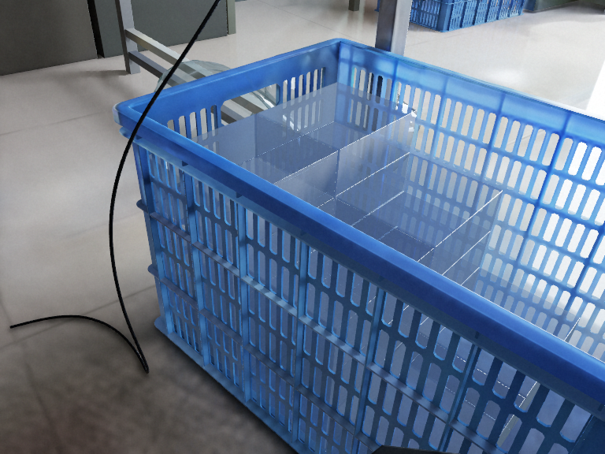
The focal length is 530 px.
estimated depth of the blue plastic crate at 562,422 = 40.8 cm
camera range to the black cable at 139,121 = 58.3 cm
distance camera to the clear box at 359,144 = 79.1 cm
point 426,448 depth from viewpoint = 54.1 cm
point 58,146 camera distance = 141.3 cm
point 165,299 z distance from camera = 84.0 cm
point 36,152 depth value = 138.1 cm
